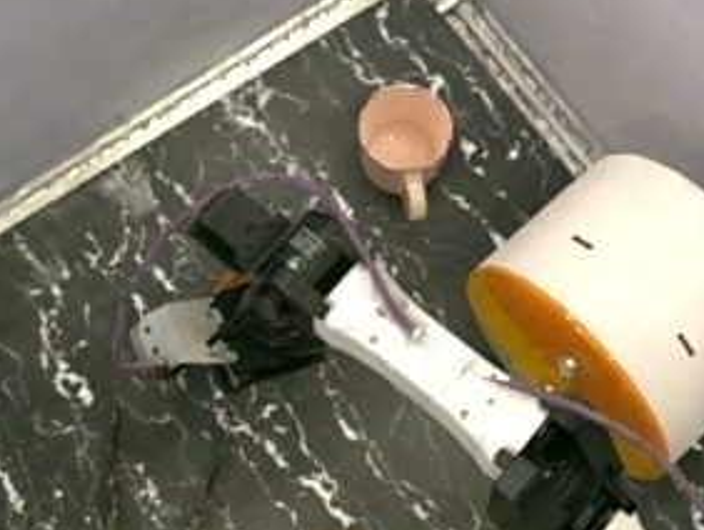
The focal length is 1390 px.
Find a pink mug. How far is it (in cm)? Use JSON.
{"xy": [398, 118], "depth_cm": 143.6}
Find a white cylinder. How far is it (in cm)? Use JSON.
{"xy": [612, 311], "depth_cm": 112.6}
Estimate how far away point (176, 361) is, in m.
1.136
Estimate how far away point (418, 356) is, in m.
0.997
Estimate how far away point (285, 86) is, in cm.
146.9
